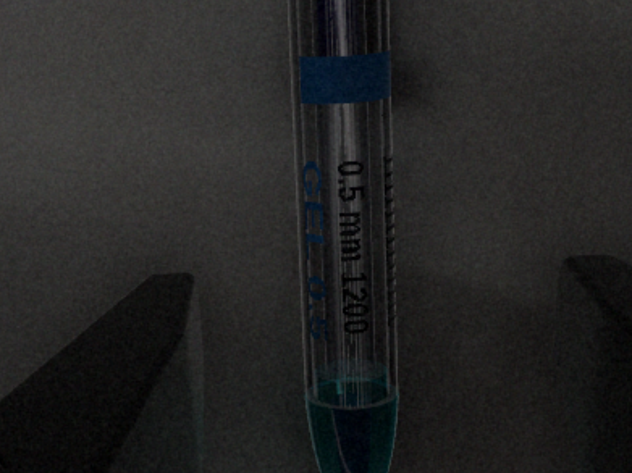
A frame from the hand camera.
**Which sits closer to the camera, the surface at (146, 50) or the surface at (157, 435), in this frame?**
It looks like the surface at (157, 435) is nearer.

**Could you estimate how far the surface at (514, 244) is from the camera? In centimetres, please. Round it.**
The camera is 14 cm from the surface at (514, 244).

**Estimate the real-world distance between the surface at (514, 244) and the surface at (28, 171). In centimetres, please. Round it.**
Roughly 5 cm in a straight line.

**the camera and the surface at (309, 81) more than 7 cm apart?**
Yes.

**What is the true 3D distance from the surface at (157, 435) to the surface at (309, 81)? In centimetres, please. Round it.**
I'd say 5 cm.

**Could you check if the surface at (28, 171) is closer to the camera than 9 cm?**
No.

**Let me know the depth of the surface at (477, 230). In centimetres, please. Round it.**
Maybe 14 cm.

**How far is the surface at (303, 393) from me, looking through this camera? In centimetres, please. Round it.**
Around 14 cm.

